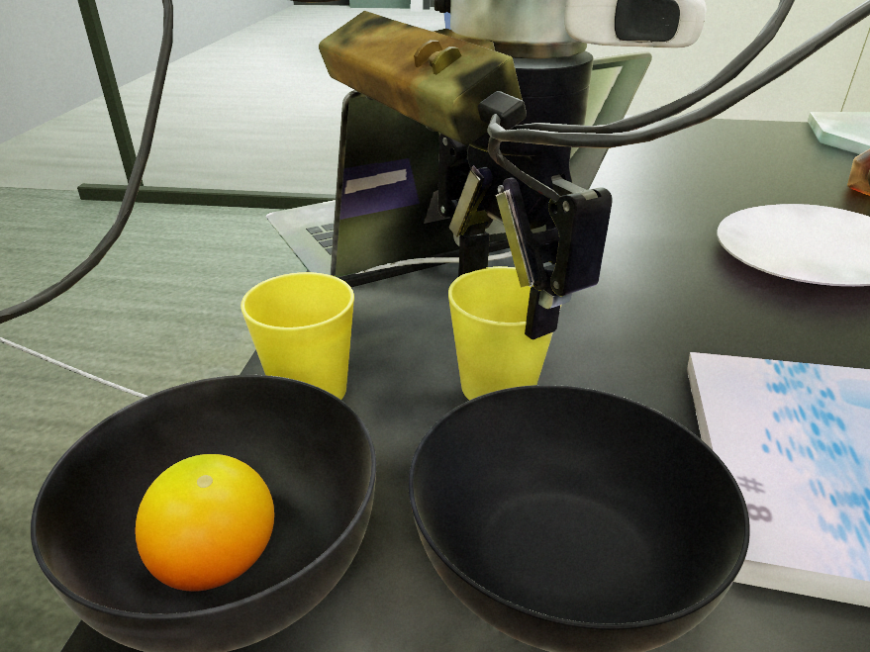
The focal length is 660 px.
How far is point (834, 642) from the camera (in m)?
0.342
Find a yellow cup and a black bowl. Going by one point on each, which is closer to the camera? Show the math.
Yellow cup: pixel (301, 309), depth ≈ 50.9 cm
Black bowl: pixel (570, 566), depth ≈ 37.3 cm
Depths: 37.3 < 50.9
Closer: black bowl
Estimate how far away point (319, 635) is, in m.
0.347
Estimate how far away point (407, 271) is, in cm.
66.4
